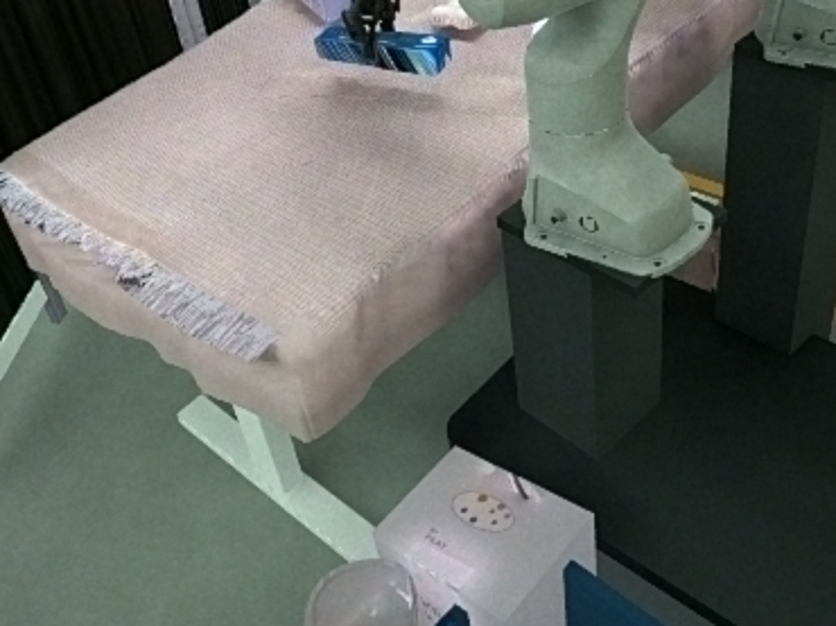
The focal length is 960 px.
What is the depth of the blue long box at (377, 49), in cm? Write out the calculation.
True span ≈ 21.9 cm
Opposite edges: (314, 44), (451, 56)
Span in the image = √((451 - 314)² + (56 - 44)²) = 138 px
Depth = focal length × true span / span in the image = 960 × 21.9 / 138 = 152.3 cm
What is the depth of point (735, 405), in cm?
157.6
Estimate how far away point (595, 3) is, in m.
0.999
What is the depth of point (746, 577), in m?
1.347
